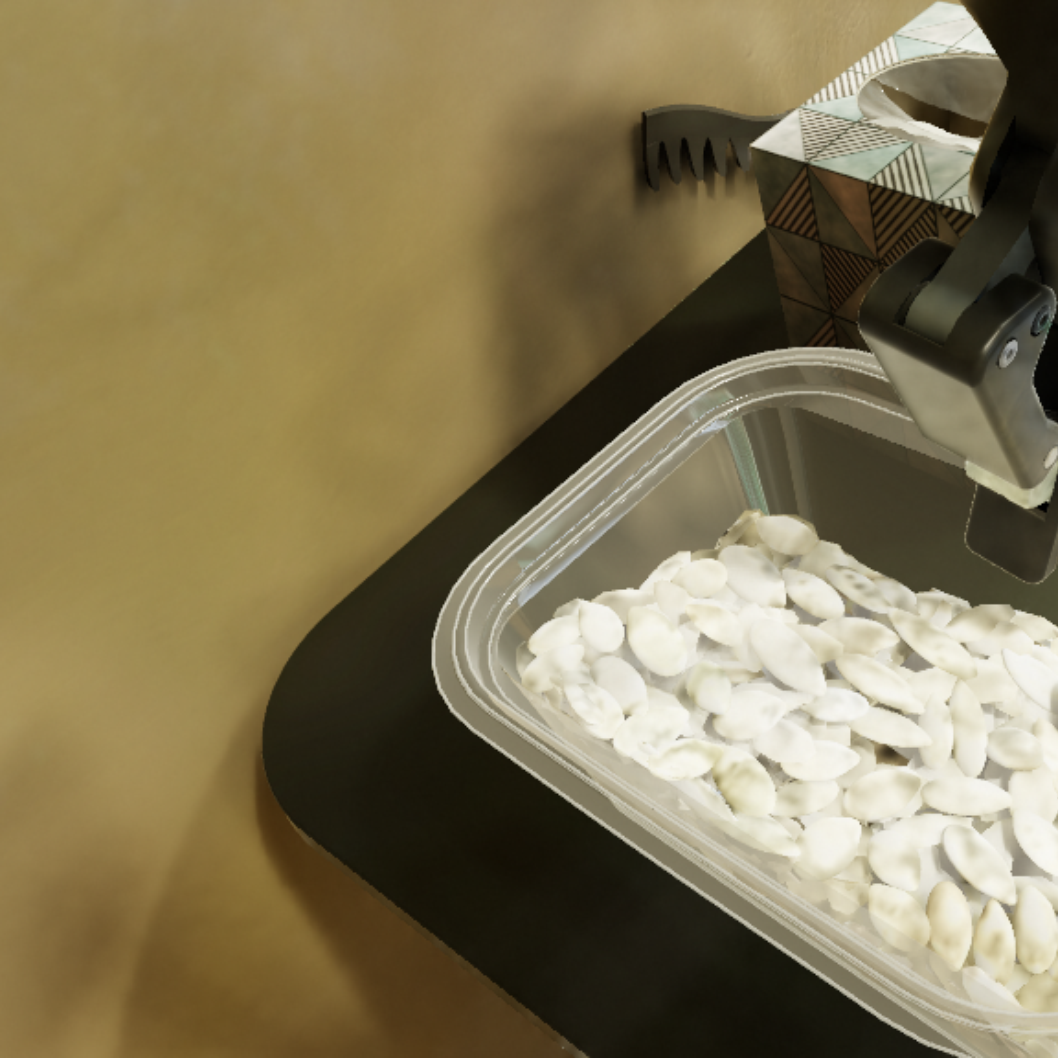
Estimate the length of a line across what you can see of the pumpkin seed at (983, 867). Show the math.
Real size ≈ 2.0 cm
Edge pixels: (944, 828), (1015, 899)
Apparent size = √((1015 − 944)² + (899 − 828)²) = 100 px
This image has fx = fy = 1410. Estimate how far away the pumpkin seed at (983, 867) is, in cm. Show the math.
Depth = focal length × real size ÷ apparent size = 1410 × 2.0 ÷ 100 = 28.2 cm
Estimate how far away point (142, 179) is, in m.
0.452
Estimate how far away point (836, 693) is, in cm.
31.5
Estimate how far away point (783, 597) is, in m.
0.339
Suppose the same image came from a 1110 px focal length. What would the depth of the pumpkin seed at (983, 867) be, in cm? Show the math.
Depth = focal length × real size ÷ apparent size = 1110 × 2.0 ÷ 100 = 22.2 cm
